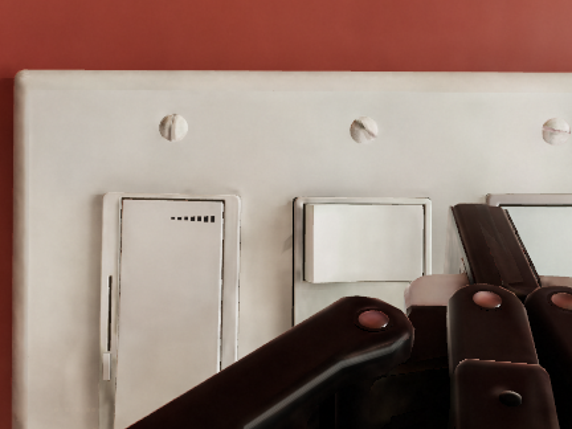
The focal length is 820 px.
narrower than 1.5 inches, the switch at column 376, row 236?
yes

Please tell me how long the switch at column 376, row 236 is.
1.1 inches

